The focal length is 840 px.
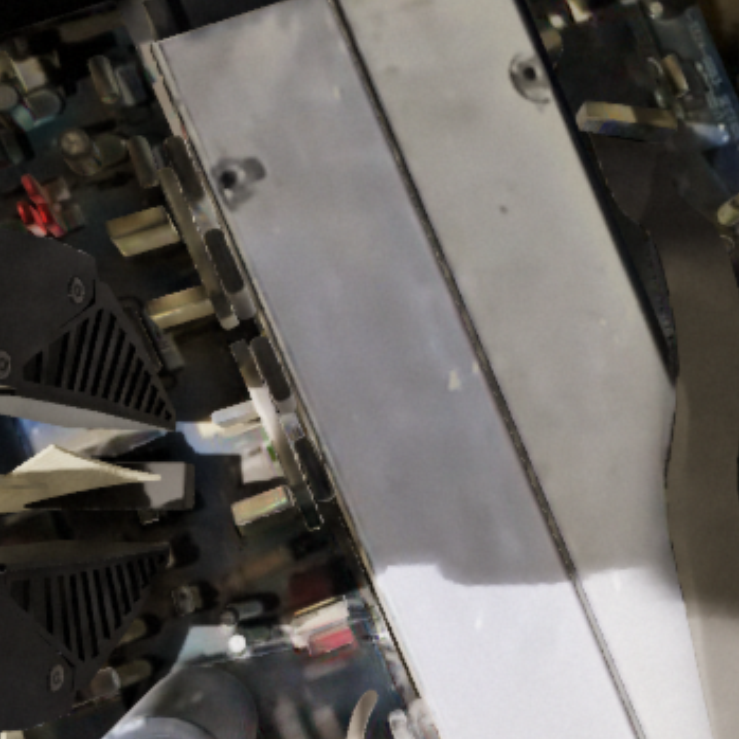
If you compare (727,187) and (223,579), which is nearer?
(223,579)

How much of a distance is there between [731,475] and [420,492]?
66mm

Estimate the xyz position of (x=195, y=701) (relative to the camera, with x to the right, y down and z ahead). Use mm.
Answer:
(-37, 72, 178)

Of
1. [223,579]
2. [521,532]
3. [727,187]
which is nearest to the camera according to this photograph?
[521,532]

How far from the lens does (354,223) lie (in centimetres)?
17.8

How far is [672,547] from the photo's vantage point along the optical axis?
0.169m

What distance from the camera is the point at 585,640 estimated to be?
167 millimetres

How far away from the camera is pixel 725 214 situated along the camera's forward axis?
0.773 ft

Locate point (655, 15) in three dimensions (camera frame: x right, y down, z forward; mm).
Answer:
(84, -102, 250)

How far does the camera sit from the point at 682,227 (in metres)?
0.186

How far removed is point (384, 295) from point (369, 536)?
4.9 centimetres

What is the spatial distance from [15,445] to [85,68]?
3.91 inches

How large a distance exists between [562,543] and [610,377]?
0.121 feet

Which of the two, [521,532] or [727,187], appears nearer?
[521,532]

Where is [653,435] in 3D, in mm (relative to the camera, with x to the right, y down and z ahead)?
(61, 14, 175)

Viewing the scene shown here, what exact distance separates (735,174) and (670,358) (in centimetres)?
9.6

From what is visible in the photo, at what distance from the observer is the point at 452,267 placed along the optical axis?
177 mm

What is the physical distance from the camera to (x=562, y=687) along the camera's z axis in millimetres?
165

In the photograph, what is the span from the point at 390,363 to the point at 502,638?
0.061 m

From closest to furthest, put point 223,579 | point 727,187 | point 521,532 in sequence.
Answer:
1. point 521,532
2. point 223,579
3. point 727,187

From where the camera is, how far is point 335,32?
7.23 inches

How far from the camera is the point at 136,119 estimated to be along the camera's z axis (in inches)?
9.25
